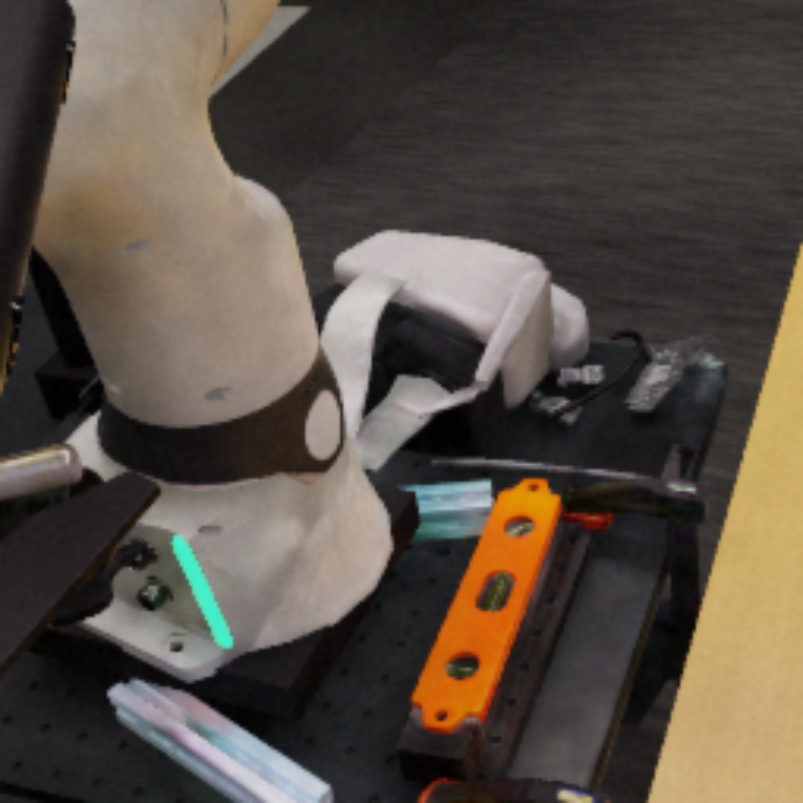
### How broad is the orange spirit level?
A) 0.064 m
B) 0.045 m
B

